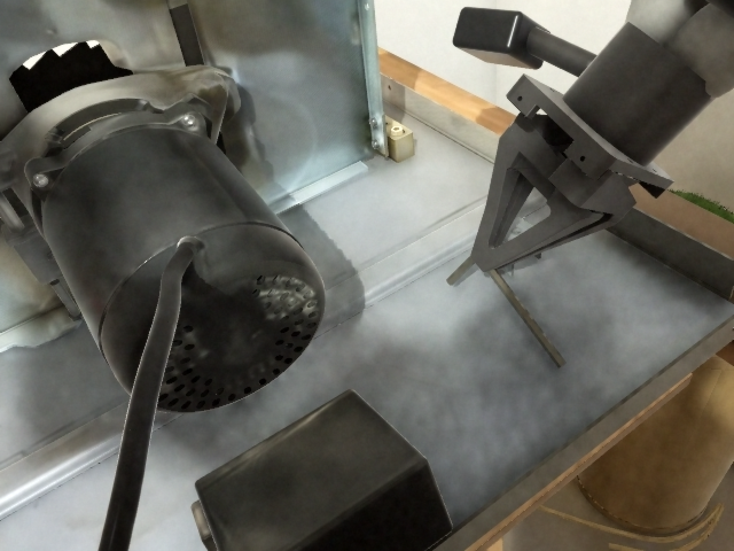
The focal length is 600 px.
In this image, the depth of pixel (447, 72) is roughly 119.1 cm.
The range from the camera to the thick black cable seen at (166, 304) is 19.8 cm.
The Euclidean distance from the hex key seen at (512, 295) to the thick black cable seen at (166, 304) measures 21.2 cm.
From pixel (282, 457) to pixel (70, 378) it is 19.0 cm.
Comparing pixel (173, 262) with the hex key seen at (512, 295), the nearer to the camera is pixel (173, 262).
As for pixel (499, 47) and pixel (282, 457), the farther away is pixel (499, 47).
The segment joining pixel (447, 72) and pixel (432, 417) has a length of 99.9 cm.
